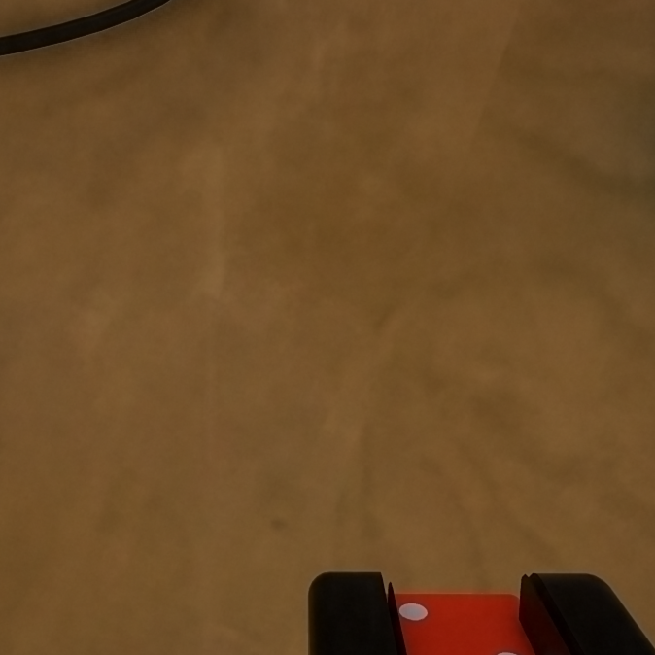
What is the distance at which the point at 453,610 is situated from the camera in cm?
6.9

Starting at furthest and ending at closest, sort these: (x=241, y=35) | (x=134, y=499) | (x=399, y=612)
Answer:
(x=134, y=499) > (x=241, y=35) > (x=399, y=612)

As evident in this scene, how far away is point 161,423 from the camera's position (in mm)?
172

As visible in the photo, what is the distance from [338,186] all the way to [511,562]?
99mm

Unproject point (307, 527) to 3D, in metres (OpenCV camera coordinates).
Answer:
(-0.005, 0.048, 0.178)

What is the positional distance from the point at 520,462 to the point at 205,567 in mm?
80

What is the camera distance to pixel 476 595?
0.235 ft

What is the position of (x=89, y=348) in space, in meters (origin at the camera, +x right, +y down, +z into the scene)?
(-0.055, 0.005, 0.169)

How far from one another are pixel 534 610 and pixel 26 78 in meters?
0.15

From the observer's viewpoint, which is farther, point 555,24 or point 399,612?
point 555,24

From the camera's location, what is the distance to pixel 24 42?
0.440 feet

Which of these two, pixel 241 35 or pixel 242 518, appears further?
pixel 242 518

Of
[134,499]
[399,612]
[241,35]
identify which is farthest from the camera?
[134,499]

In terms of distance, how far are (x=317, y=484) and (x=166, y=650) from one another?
0.06 metres

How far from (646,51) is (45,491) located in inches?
6.67

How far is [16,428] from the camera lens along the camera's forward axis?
0.565 feet

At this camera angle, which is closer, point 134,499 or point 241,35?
point 241,35

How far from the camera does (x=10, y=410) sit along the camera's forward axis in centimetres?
17.1

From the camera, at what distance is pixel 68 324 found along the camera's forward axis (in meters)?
0.17

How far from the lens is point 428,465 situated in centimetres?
17.5

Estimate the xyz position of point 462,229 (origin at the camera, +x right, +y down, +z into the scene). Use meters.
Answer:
(0.030, -0.022, 0.164)

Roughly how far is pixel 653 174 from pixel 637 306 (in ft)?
0.10

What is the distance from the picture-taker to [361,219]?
0.16m
